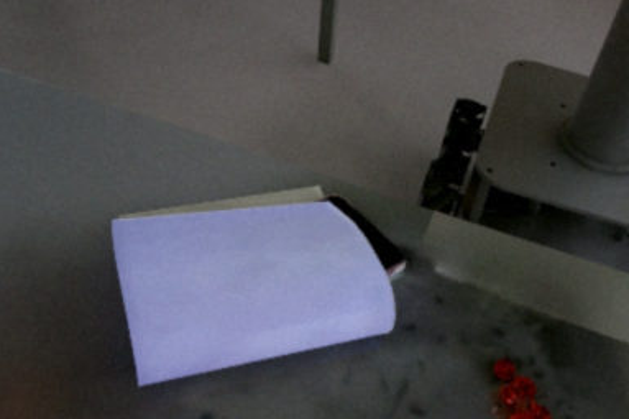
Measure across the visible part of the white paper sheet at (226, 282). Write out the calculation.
True span ≈ 15.0 cm
Opposite edges: (123, 302), (375, 255)
Span in pixels = sqrt((375 - 123)^2 + (302 - 255)^2) = 256 px
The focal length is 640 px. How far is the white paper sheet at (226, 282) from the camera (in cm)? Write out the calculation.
Depth = focal length * true span / span in pixels = 640 * 15.0 / 256 = 37.5 cm
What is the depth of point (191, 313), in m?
0.354
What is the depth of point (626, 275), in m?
0.487
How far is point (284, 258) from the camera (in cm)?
39.1
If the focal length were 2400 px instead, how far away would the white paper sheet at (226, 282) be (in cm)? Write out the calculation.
Depth = focal length * true span / span in pixels = 2400 * 15.0 / 256 = 140.6 cm
